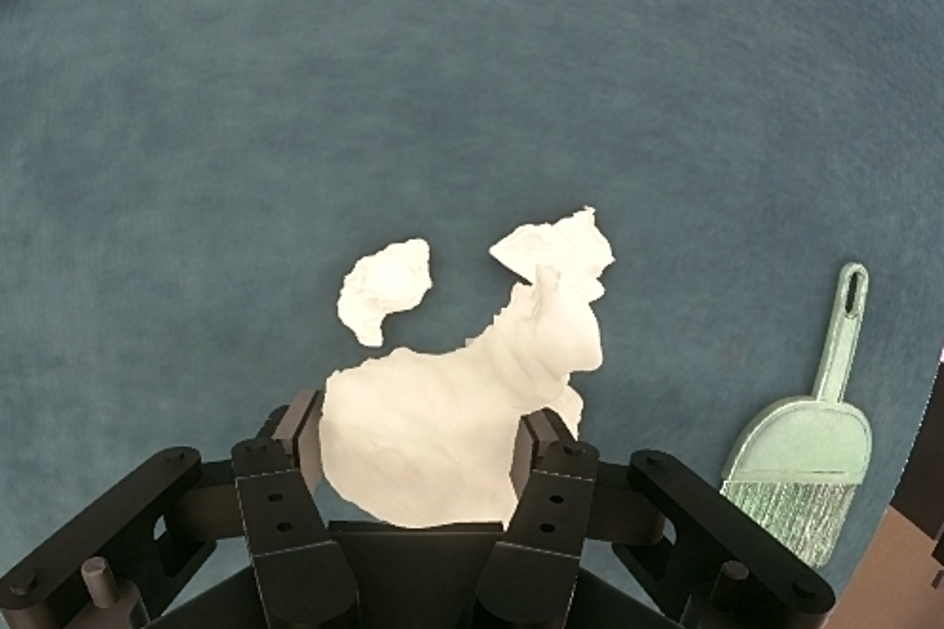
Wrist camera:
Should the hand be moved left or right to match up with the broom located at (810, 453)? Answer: Right for the broom located at (810, 453).
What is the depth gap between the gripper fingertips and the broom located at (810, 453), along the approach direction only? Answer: 68 mm ahead.
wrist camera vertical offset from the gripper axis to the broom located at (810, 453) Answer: Move 53 mm down.
